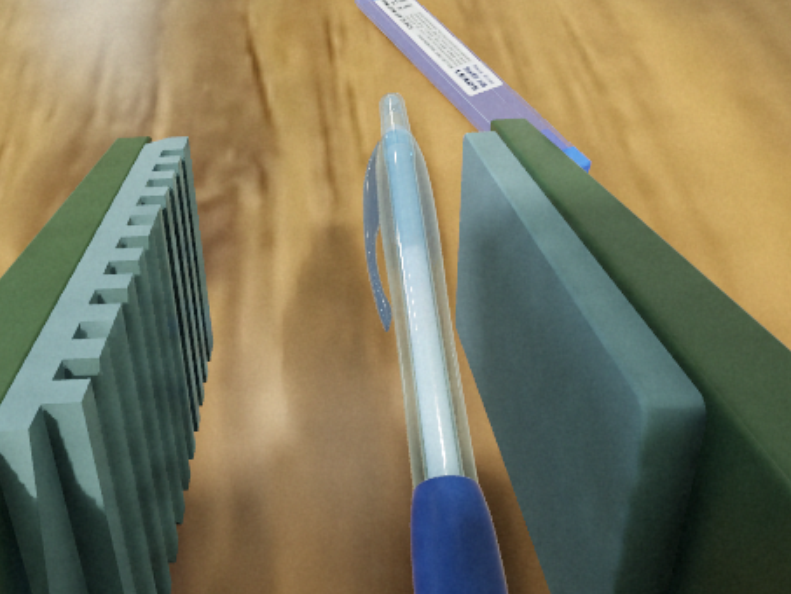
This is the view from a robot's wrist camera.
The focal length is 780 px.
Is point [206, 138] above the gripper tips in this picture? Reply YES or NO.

YES.

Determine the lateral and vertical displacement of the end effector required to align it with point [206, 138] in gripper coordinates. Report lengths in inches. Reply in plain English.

Move 0.9 inches to the left and 0.6 inches down.

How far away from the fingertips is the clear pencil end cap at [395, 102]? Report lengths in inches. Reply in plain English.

approx 3.2 inches

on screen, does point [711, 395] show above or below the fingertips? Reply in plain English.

In the photo, point [711, 395] is below the fingertips.

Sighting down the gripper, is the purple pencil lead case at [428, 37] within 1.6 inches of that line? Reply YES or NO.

YES

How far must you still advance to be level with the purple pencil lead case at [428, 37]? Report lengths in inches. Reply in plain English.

Still 4.1 inches.

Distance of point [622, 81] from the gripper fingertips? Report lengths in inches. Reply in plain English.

Around 4.7 inches, I'd say.

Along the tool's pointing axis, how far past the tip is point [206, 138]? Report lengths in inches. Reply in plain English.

Estimated 3.3 inches.

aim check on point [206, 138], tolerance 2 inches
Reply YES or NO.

YES

